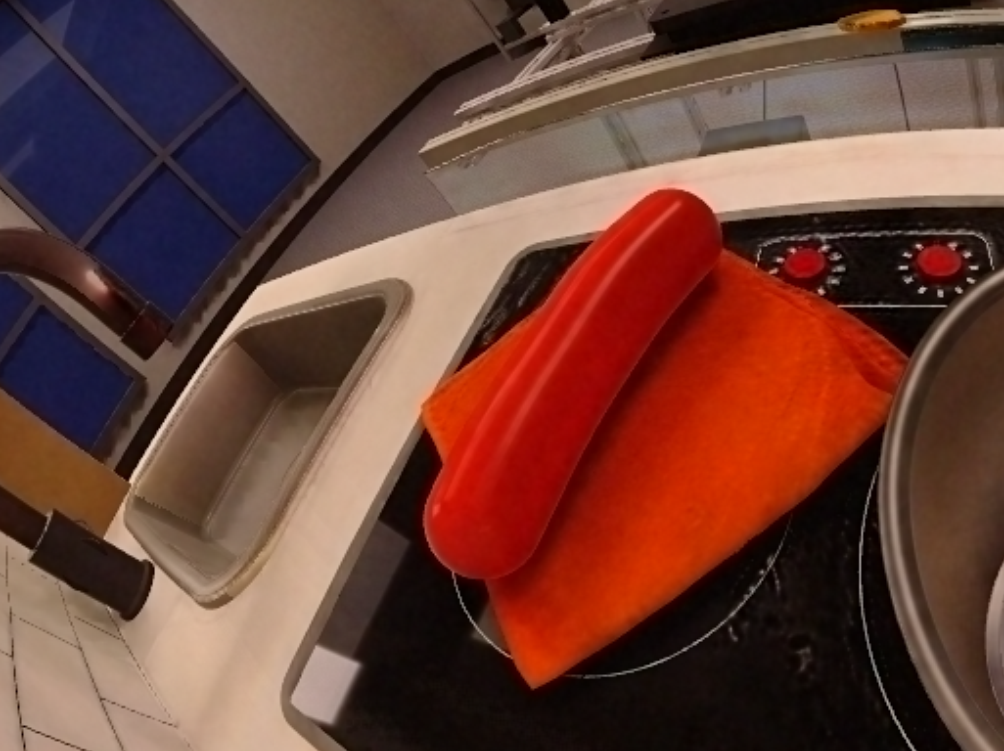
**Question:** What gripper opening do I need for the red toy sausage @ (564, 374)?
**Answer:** Around 25 mm, I'd say.

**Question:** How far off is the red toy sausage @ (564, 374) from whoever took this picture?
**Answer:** The camera is 123 mm from the red toy sausage @ (564, 374).

